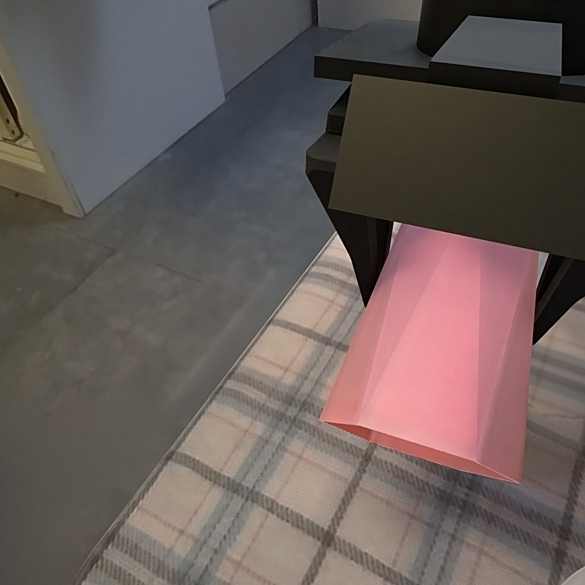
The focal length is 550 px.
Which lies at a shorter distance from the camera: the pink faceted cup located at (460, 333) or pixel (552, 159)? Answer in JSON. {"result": "pixel (552, 159)"}
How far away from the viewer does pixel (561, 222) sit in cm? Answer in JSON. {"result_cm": 8.2}
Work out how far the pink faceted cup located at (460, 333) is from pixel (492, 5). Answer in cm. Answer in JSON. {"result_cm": 9.4}
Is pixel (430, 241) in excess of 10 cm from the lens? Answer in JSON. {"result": true}
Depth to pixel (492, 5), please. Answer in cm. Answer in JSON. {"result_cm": 13.4}
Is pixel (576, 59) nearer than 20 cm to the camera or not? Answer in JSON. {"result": true}
